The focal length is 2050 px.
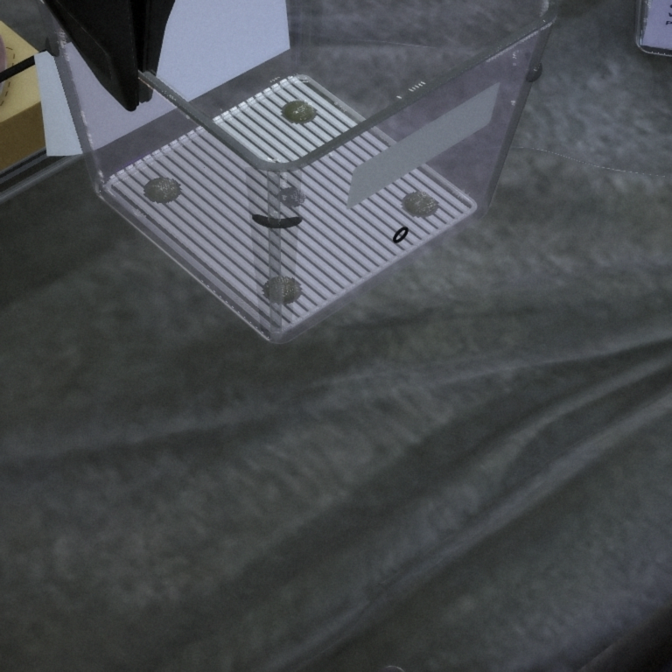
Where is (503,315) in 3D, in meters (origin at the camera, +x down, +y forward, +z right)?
(-0.006, 0.619, 0.051)

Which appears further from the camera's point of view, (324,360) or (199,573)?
(324,360)

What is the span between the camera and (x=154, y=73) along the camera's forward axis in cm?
49.8

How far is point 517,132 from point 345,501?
0.159 meters

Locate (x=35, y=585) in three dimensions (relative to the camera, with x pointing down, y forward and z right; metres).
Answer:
(0.067, 0.547, -0.080)

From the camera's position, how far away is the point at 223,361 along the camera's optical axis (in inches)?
23.61

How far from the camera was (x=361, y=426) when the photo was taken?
0.588m

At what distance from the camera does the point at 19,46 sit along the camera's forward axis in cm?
64.4

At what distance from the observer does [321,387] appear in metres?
0.596

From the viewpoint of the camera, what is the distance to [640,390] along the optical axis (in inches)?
23.38

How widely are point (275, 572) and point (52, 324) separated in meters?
0.110

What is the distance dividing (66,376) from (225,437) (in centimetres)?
5.0

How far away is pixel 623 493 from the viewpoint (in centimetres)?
55.4

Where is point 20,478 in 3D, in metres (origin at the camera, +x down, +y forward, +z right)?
(0.039, 0.568, -0.087)

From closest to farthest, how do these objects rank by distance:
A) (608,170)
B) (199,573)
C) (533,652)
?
(533,652)
(199,573)
(608,170)

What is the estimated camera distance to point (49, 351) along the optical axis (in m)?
0.598

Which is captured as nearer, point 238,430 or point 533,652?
point 533,652

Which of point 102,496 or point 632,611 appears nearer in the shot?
point 632,611

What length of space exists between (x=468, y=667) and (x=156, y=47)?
17.2 cm

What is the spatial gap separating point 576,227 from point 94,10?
229mm

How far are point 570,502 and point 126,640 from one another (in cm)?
12.3

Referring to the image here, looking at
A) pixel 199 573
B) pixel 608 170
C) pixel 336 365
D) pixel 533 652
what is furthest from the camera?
pixel 608 170

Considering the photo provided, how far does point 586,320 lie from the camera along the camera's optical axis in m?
0.623
